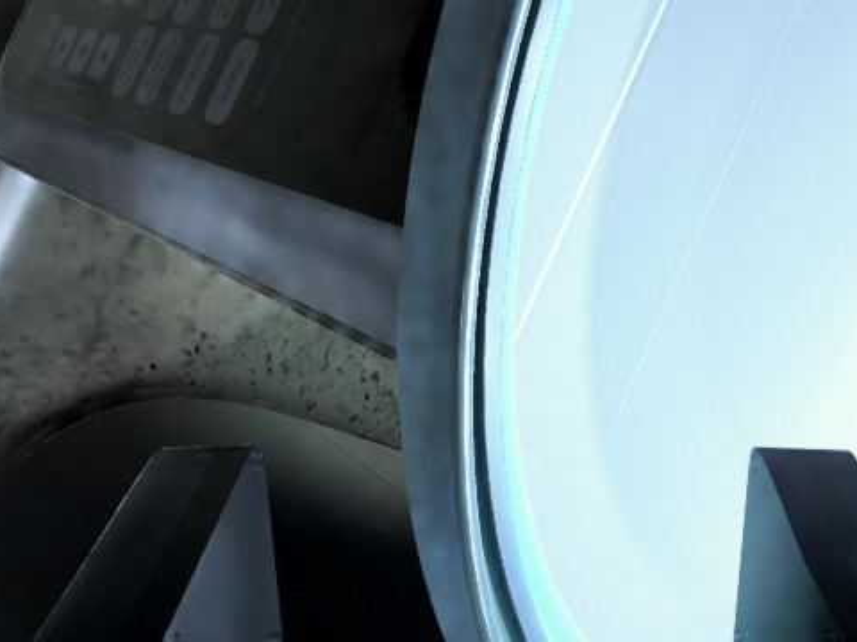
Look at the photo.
approach-axis distance from fingertips to the spot at pixel (183, 246): 12.5 centimeters
the spot at pixel (183, 246) horizontal offset from tool tip: 6.3 centimeters left
the spot at pixel (407, 439) distance (gripper tips): 3.4 centimeters
distance, fingertips to the spot at pixel (20, 443): 34.7 centimeters
